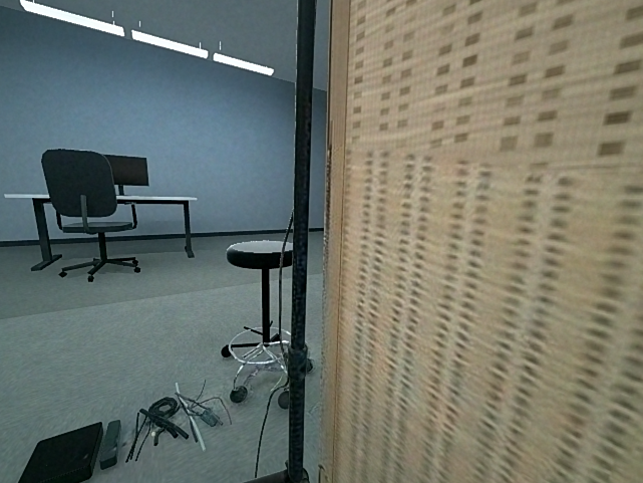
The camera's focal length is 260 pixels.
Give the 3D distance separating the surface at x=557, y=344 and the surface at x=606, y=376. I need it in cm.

3.3 cm

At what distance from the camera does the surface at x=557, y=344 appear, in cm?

22.9 cm

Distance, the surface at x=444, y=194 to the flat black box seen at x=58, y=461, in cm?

114.9 cm

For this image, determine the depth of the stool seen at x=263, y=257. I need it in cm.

88.9 cm

